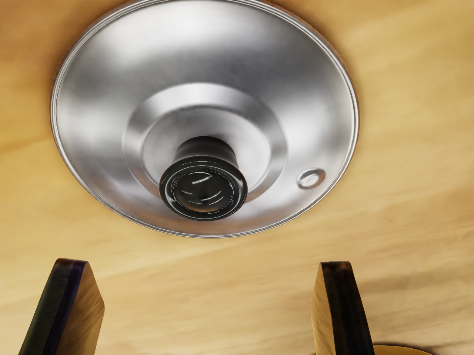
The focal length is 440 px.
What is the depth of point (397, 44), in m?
0.13
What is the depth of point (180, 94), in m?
0.12
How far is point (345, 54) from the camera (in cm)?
12.7
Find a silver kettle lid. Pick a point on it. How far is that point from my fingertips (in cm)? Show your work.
Where the fingertips would meet: at (207, 271), depth ≈ 10.9 cm
Silver kettle lid: at (271, 140), depth ≈ 13.1 cm
Ahead = object depth − fingertip depth = 13.1 − 10.9 = 2.2 cm
Right of the fingertips ≈ 1.8 cm
Down from the fingertips ≈ -3.4 cm
Straight-line distance = √(ahead² + right² + down²) = √(2.2² + 1.8² + (-3.4)²) = 4.4 cm
